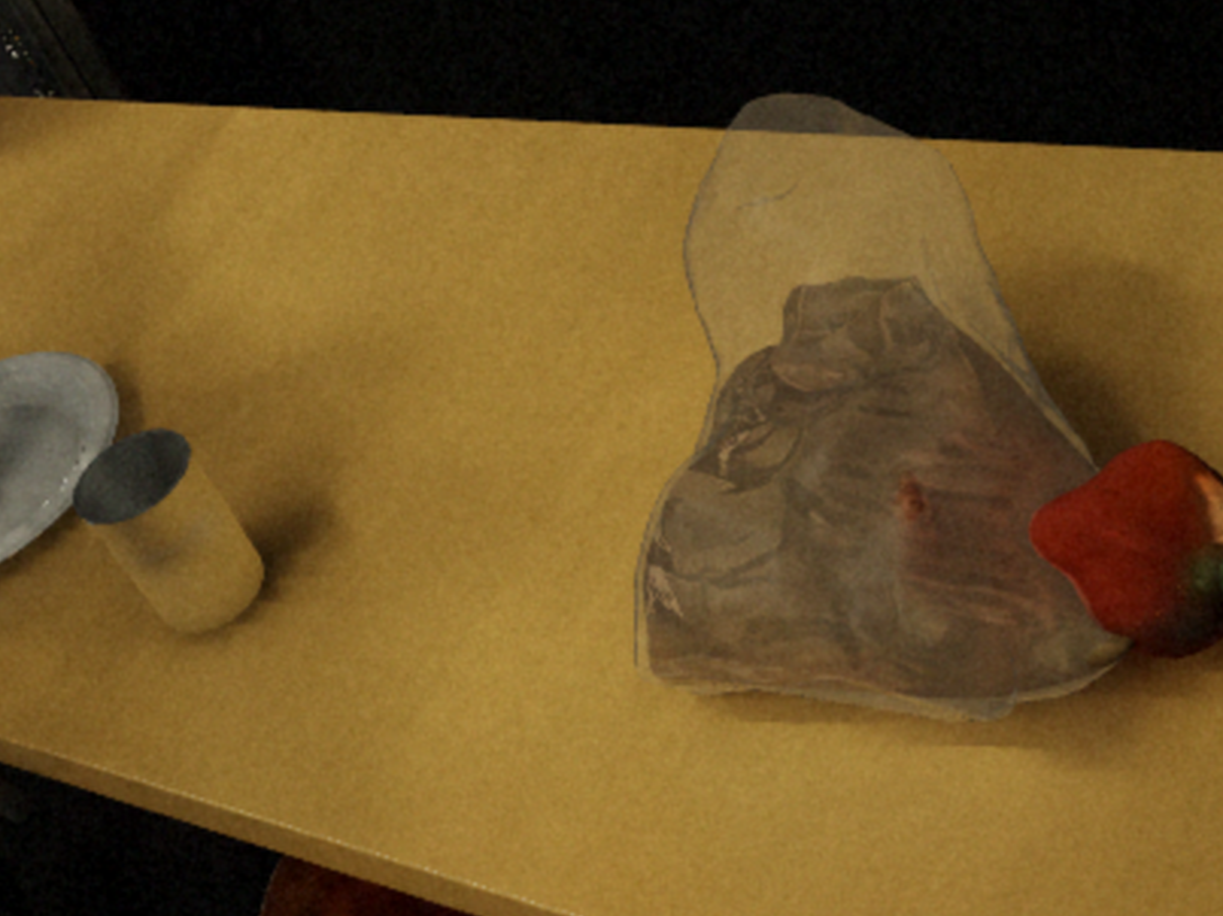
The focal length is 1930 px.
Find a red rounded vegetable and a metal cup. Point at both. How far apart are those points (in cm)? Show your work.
Red rounded vegetable: pixel (1166, 596), depth ≈ 67.5 cm
Metal cup: pixel (195, 586), depth ≈ 87.7 cm
Offset across the image ≈ 38.3 cm
Depth offset = 87.7 - 67.5 = 20.2 cm
Distance = sqrt(offset across the image^2 + depth offset^2) = sqrt(38.3^2 + 20.2^2) = 43.3 cm
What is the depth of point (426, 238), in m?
1.07
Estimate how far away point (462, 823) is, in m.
0.77
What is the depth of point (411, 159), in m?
1.13
